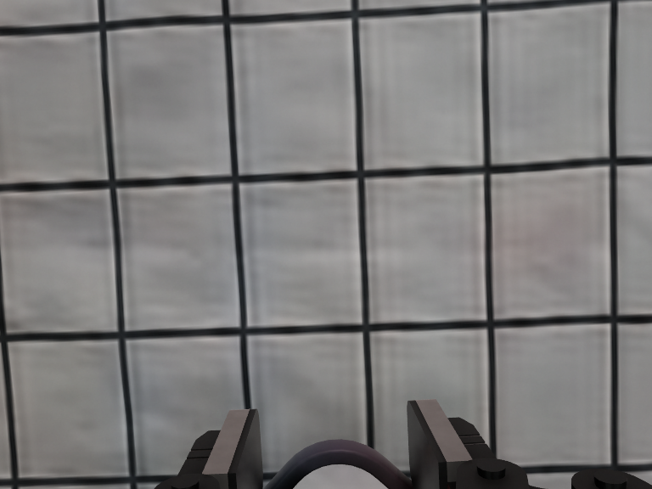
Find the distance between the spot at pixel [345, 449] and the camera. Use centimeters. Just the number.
14.8
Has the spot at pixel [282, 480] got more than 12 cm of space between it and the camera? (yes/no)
Yes.
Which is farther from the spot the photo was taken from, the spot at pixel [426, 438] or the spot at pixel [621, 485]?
spot at pixel [426, 438]
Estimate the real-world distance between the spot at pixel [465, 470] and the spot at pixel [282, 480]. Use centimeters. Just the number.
5.5
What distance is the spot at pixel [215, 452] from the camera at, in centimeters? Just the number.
12.6
